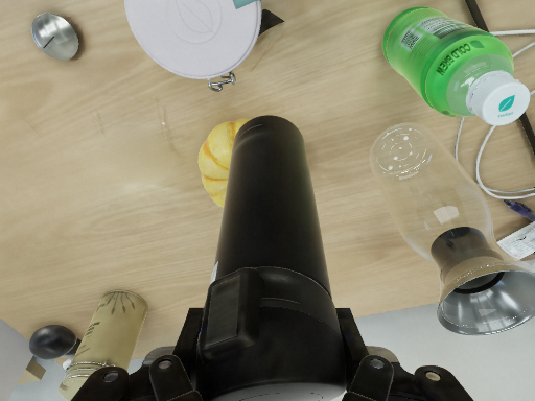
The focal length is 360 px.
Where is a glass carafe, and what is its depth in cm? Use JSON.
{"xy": [457, 219], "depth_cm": 31.7}
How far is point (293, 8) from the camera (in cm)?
39.0
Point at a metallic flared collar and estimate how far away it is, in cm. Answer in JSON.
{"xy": [469, 288], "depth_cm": 32.0}
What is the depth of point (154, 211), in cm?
55.4
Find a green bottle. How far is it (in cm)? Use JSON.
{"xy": [426, 49], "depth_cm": 29.3}
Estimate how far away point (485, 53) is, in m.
0.254
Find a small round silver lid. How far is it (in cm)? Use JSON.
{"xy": [57, 42], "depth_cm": 39.8}
